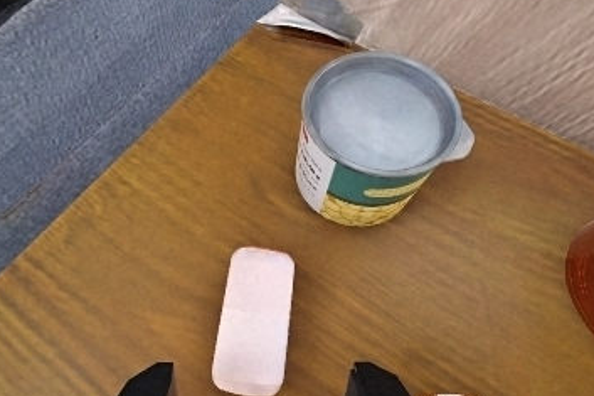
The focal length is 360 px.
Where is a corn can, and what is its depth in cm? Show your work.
Location: (352, 201)
Edge pixels: (296, 163), (407, 202)
Size in pixels = √((407 - 296)² + (202 - 163)²) = 118 px
True size ≈ 5.7 cm
Distance from the camera = focal length × true size / size in pixels = 360 × 5.7 / 118 = 17.4 cm
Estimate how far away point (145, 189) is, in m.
0.20
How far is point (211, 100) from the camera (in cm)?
22.7
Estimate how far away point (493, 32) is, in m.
0.19
